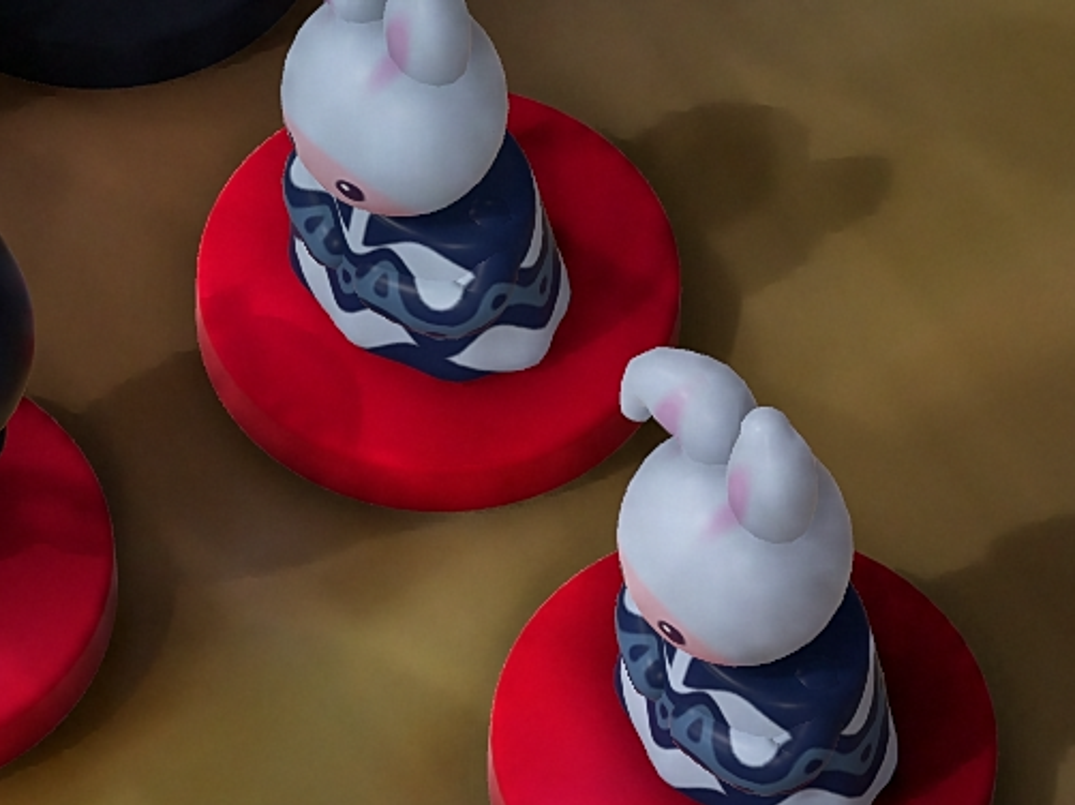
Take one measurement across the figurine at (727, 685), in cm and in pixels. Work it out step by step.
Physical size ≈ 4.4 cm
Edges: (539, 607), (993, 795)
Apparent size = √((993 − 539)² + (795 − 607)²) = 491 px
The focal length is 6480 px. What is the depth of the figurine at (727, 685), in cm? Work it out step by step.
Distance = focal length × physical size ÷ apparent size = 6480 × 4.4 ÷ 491 = 58.1 cm
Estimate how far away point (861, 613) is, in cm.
56.4
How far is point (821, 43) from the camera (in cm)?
62.9
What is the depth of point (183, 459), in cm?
60.1
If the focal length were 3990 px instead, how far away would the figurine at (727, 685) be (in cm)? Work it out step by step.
Distance = focal length × physical size ÷ apparent size = 3990 × 4.4 ÷ 491 = 35.8 cm
